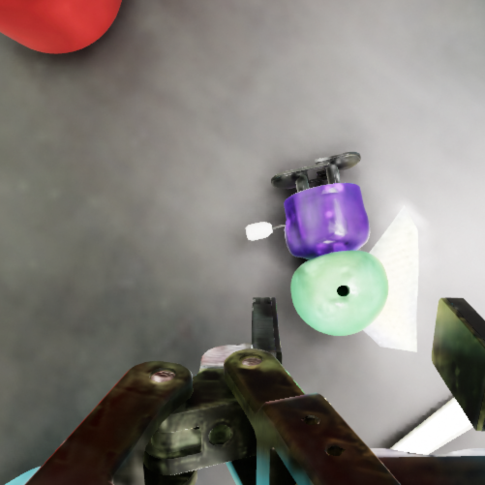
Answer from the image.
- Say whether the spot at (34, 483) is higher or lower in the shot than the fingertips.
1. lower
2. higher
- 1. lower
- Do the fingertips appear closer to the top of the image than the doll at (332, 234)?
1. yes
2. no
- 2. no
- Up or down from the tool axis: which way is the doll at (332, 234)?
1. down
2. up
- 2. up
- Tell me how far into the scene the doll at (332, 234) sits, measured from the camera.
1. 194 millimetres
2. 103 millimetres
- 1. 194 millimetres
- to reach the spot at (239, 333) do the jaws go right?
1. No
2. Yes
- 1. No
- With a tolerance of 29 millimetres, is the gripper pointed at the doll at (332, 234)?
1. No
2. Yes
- 2. Yes
